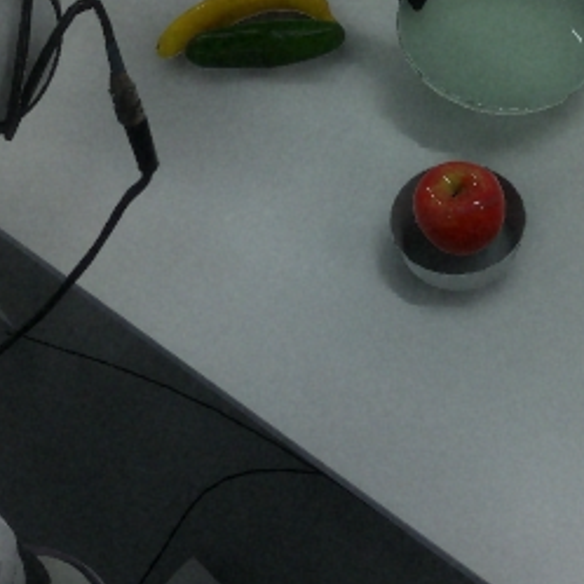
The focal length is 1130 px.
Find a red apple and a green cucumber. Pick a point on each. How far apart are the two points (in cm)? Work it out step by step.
Red apple: pixel (477, 198), depth ~ 95.9 cm
Green cucumber: pixel (214, 48), depth ~ 116.1 cm
Offset across the image ~ 29.0 cm
Depth offset = 116.1 - 95.9 = 20.2 cm
Total distance = sqrt(offset across the image**2 + depth offset**2) = sqrt(29.0**2 + 20.2**2) = 35.3 cm
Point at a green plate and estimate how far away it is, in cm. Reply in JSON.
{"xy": [496, 15], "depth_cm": 112.7}
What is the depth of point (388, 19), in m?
1.20
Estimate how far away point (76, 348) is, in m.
1.89
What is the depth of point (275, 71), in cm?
117.6
